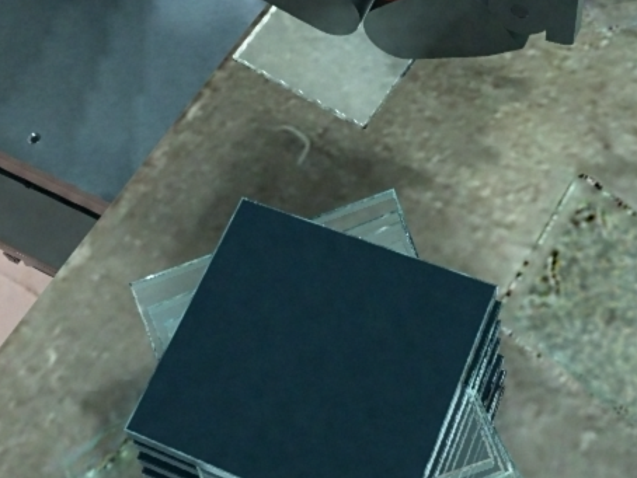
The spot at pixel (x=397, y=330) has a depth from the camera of 14.3 inches.
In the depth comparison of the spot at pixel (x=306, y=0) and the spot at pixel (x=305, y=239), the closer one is the spot at pixel (x=305, y=239).
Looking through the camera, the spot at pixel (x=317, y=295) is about 14.6 inches away.
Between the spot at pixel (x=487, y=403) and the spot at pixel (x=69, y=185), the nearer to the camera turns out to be the spot at pixel (x=487, y=403).
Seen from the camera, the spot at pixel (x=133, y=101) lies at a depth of 35.9 inches.
